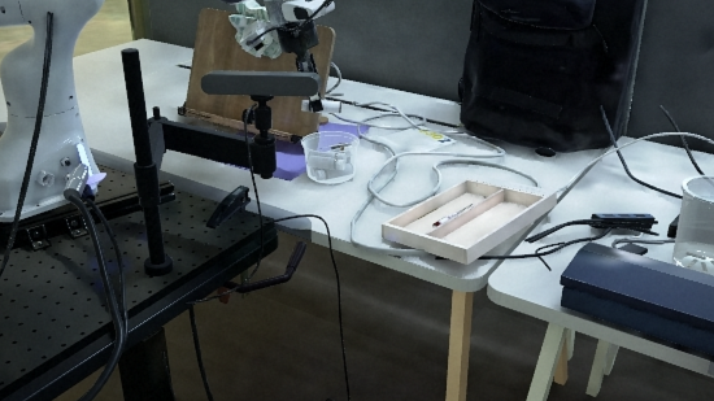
The distance from the camera to the dark blue long block at (628, 313) is 107 cm.
Out of the clear tub at (320, 168) and the clear container at (708, 238), the one further from the camera is the clear tub.
Checking the spot at pixel (565, 216) against the spot at pixel (473, 72), the farther from the camera turns out to be the spot at pixel (473, 72).
The image puts the small black hub at (630, 217) at a depth of 132 cm.
distance from the dark blue long block at (628, 313) to the light wooden tray at (493, 212) is roughly 36 cm
Of the light wooden tray at (493, 212) and the spot at pixel (34, 64), the one nearer the lens is the spot at pixel (34, 64).
From the camera's viewpoint, the farther of the spot at pixel (673, 184) and the spot at pixel (112, 90) is the spot at pixel (112, 90).
